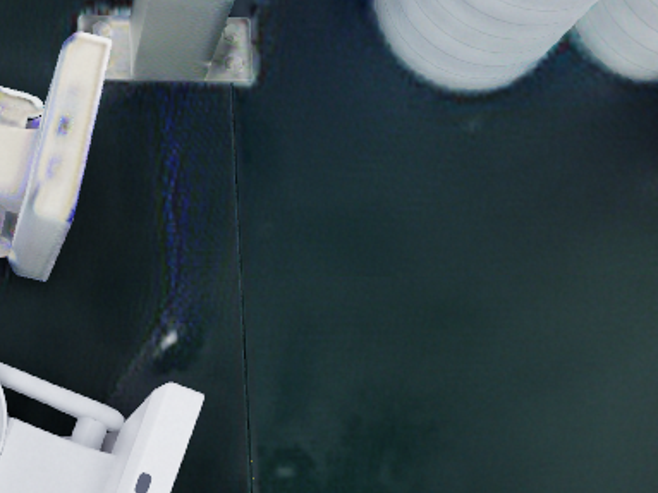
What's the as-the-crow-flies distance from the spot at x=177, y=389 to the spot at x=2, y=236, in inches? Answer: around 7.0in
How far is the spot at x=153, y=67 from the spot at x=383, y=7, in inches? Answer: around 5.9in
The spot at x=177, y=389 and the spot at x=454, y=21: which one is nearer to the camera? Answer: the spot at x=177, y=389
Tell me the distance from the viewpoint to the spot at x=12, y=239. Give it in inches. Answer: around 35.9in
What's the depth of the spot at x=2, y=236 in this frame, in inches? Answer: around 35.9in
distance camera the spot at x=184, y=66
Give it in inches. Answer: around 37.5in
